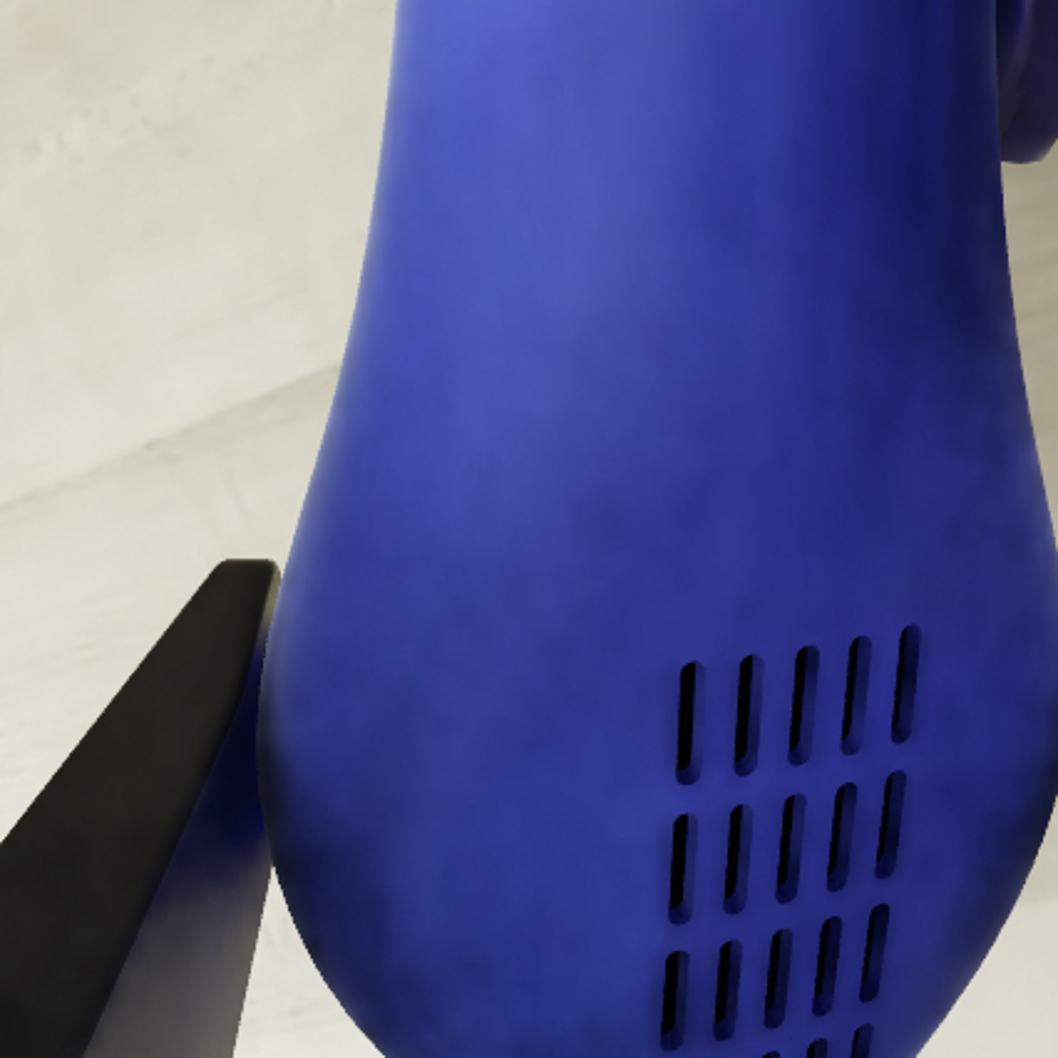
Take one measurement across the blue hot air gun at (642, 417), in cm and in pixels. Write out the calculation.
Physical size ~ 4.1 cm
Endpoints: (328, 417), (1030, 417)
Size in pixels = 1030 - 328 = 702 px
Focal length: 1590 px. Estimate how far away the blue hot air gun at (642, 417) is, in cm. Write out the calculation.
Distance from the camera = focal length * physical size / size in pixels = 1590 * 4.1 / 702 = 9.3 cm
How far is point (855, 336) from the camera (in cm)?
8.4
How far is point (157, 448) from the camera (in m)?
0.25
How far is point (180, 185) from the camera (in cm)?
25.0
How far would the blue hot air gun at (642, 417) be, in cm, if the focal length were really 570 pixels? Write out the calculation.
Distance from the camera = focal length * physical size / size in pixels = 570 * 4.1 / 702 = 3.3 cm
